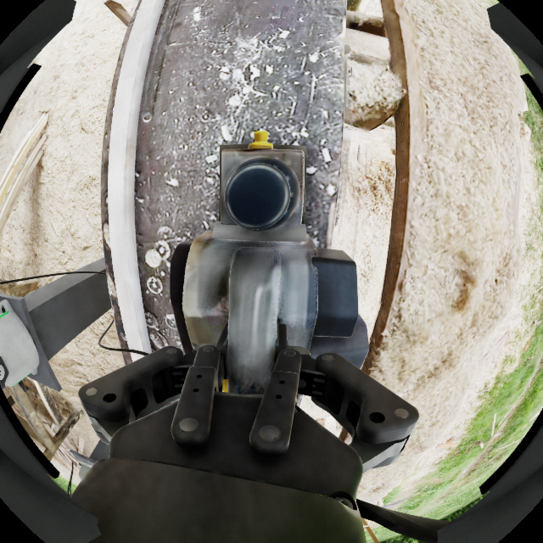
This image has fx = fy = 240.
What's the lateral misalignment of the thin pale wood strip seen at <134, 66> relative to the jaws, in cm? -> 14.6 cm to the left.
Does pointing the jaws straight at the thin pale wood strip seen at <134, 66> require an upward or a downward shift in the gripper camera image? -> Up.
